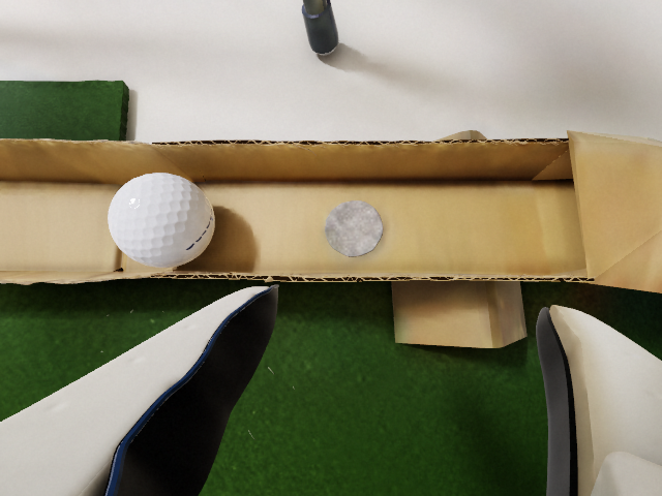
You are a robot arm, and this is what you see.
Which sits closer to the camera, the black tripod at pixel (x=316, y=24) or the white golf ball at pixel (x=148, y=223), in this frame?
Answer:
It looks like the white golf ball is nearer.
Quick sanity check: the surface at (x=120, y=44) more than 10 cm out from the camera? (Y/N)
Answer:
Y
